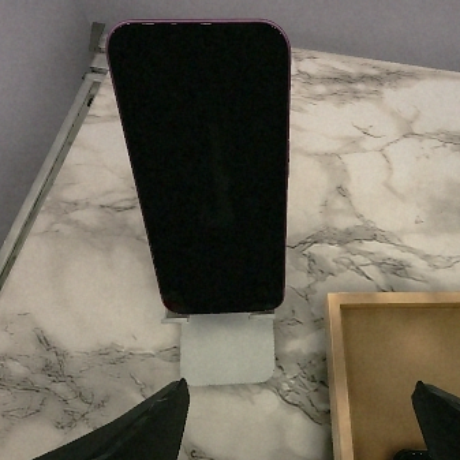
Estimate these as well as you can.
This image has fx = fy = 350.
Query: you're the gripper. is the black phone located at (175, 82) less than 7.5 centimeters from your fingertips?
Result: no
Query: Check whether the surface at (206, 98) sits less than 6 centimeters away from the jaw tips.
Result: no
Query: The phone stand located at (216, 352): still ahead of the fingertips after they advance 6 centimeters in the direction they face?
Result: yes
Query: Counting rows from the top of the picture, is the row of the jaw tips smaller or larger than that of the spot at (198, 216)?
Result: larger
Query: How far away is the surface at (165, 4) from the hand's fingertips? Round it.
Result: about 39 centimeters
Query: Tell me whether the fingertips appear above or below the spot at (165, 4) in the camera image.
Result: below
